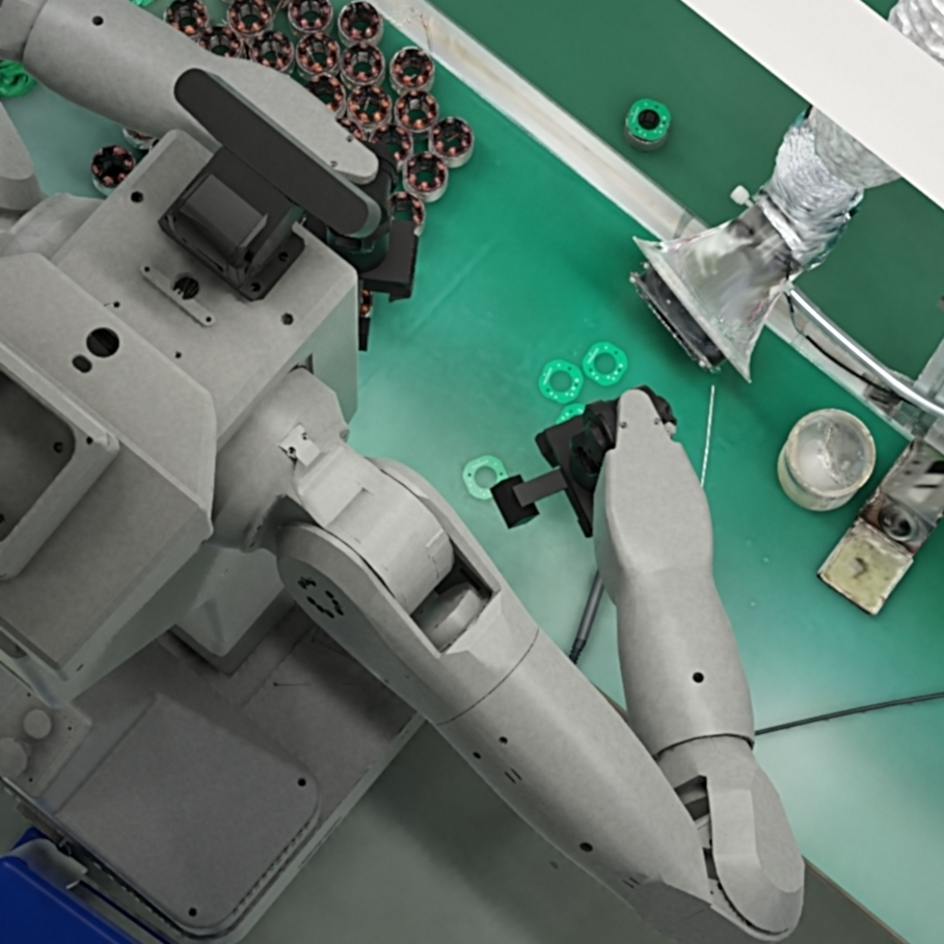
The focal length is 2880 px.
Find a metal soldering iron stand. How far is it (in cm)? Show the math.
Location: (914, 507)
Edge pixels: (884, 476), (940, 518)
Size in the image = √((940 - 884)² + (518 - 476)²) = 70 px
Physical size ≈ 6.8 cm
Distance from the camera = focal length · physical size / size in the image = 2880 · 6.8 / 70 = 279.8 cm
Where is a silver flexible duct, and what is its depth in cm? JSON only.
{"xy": [826, 169], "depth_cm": 264.1}
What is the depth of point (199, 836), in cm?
308.7
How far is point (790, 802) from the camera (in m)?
2.783
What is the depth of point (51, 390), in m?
1.994
